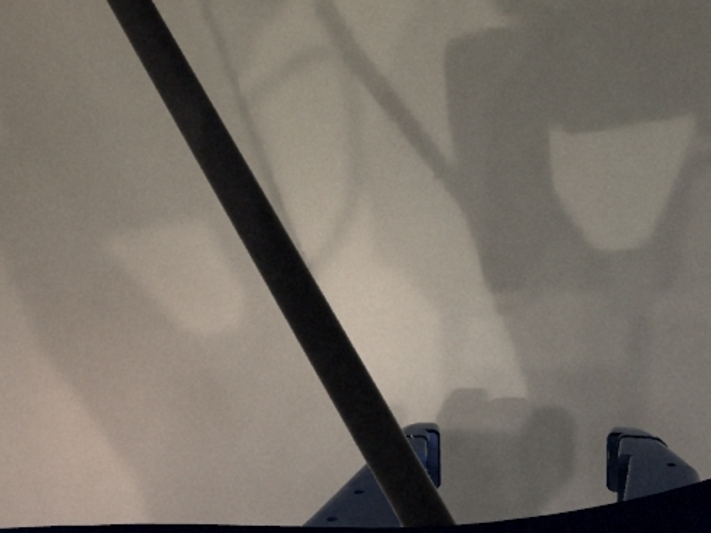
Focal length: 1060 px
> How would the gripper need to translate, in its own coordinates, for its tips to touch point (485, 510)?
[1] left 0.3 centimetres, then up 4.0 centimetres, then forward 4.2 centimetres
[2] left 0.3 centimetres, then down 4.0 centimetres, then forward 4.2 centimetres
[2] left 0.3 centimetres, then down 4.0 centimetres, then forward 4.2 centimetres
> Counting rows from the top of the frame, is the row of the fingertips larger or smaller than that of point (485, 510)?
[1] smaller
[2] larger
[1] smaller
